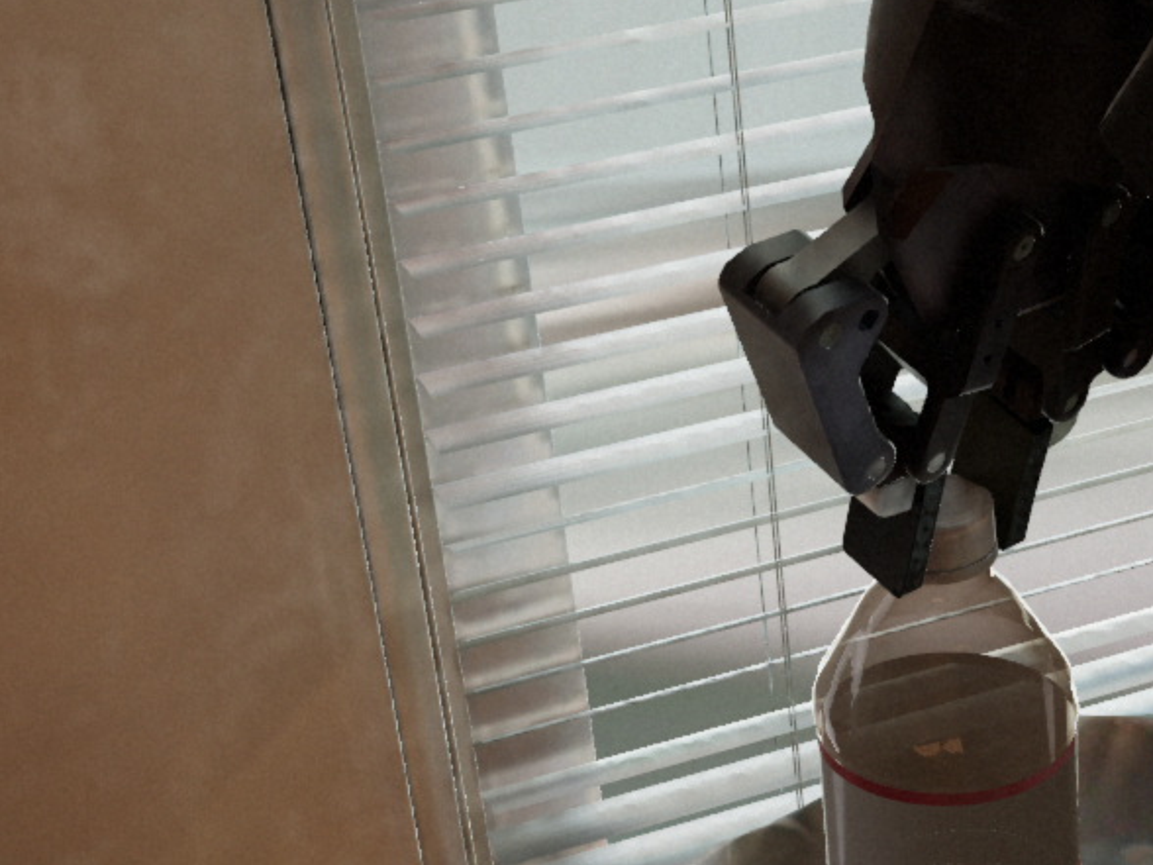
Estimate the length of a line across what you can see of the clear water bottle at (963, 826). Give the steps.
Physical size: about 6.1 cm
Edge pixels: (825, 836), (1078, 818)
Size in pixels = sqrt((1078 - 825)^2 + (836 - 818)^2) = 254 px
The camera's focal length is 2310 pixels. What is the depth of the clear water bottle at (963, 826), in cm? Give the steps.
Distance from the camera = focal length * physical size / size in pixels = 2310 * 6.1 / 254 = 55.5 cm
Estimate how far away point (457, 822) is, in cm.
74.3
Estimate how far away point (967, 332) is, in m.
0.48
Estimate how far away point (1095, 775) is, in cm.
65.5
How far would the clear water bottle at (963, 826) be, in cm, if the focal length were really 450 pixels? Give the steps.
Distance from the camera = focal length * physical size / size in pixels = 450 * 6.1 / 254 = 10.8 cm
